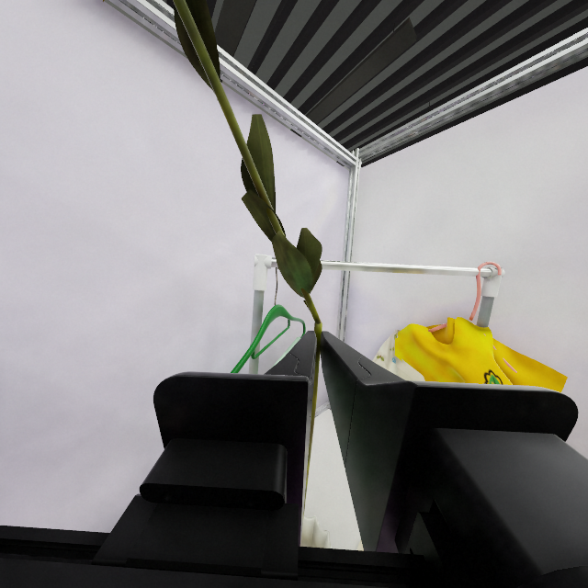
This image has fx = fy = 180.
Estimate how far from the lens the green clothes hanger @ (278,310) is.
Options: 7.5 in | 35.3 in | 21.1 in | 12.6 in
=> 12.6 in
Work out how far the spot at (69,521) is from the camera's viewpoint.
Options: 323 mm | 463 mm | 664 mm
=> 323 mm
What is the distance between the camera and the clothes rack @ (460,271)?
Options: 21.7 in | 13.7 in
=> 13.7 in
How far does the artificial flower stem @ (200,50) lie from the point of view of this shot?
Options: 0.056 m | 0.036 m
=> 0.056 m
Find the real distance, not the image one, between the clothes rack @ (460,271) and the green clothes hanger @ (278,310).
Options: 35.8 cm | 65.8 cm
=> 35.8 cm
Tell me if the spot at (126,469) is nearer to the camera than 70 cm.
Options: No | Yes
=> Yes
